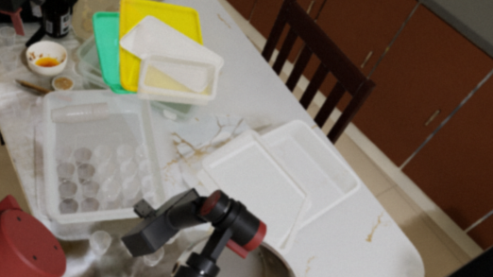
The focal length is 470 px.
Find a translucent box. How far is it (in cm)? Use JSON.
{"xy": [197, 74], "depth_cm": 125.1}
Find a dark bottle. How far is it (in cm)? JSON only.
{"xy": [58, 29], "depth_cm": 134.2}
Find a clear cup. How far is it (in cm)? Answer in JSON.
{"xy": [72, 205], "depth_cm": 103.5}
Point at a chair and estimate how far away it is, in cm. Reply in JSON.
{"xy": [340, 72], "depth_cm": 139.6}
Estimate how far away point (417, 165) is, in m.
2.260
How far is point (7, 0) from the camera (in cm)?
96.9
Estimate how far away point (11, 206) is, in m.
0.417
